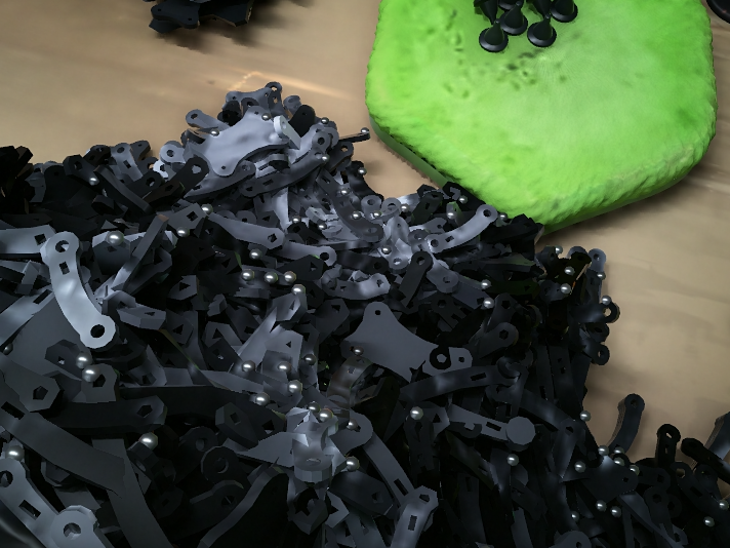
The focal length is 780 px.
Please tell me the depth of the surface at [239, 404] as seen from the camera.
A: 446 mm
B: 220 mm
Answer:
B
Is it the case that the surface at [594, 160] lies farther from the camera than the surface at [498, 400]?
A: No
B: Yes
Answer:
B
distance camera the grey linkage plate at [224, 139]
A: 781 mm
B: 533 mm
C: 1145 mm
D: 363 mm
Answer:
D
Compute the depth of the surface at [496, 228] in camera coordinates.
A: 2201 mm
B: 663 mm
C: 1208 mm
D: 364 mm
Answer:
D
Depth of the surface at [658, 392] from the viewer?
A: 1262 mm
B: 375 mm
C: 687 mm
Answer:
B
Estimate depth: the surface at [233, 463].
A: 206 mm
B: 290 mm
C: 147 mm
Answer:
A
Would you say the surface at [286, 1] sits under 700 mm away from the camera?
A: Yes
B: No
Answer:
A
